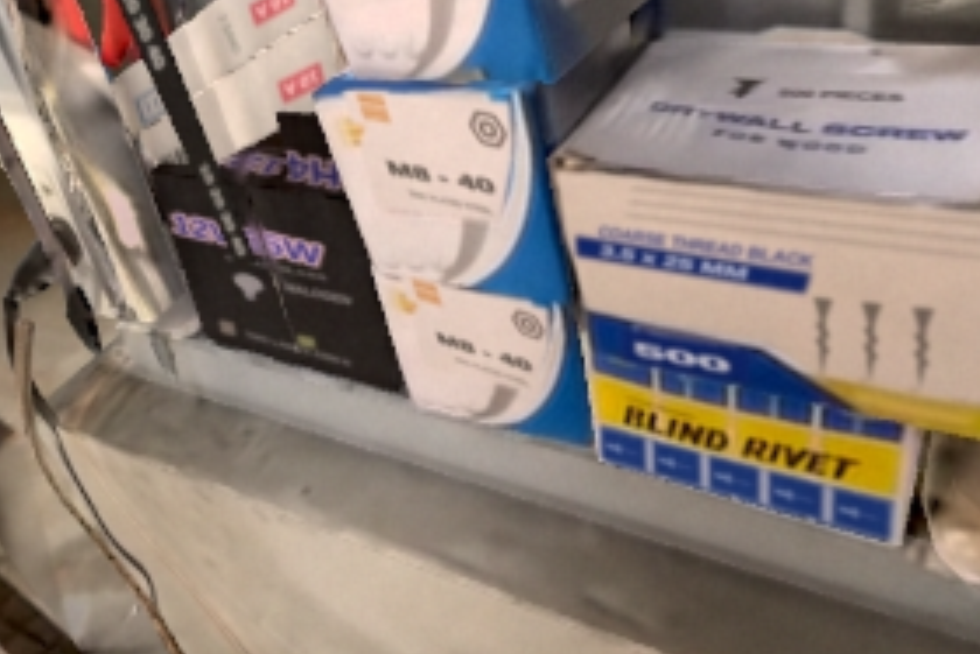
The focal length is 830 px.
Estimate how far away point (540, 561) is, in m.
0.344
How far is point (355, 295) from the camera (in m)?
0.353
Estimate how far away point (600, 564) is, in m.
0.337
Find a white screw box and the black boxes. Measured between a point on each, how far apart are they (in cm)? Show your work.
White screw box: at (771, 197), depth ≈ 21.4 cm
Black boxes: at (299, 253), depth ≈ 35.5 cm
Gap across the image ≈ 14.8 cm
Depth gap = 35.5 − 21.4 = 14.1 cm
Total distance = √(gap across the image² + depth gap²) = √(14.8² + 14.1²) = 20.4 cm
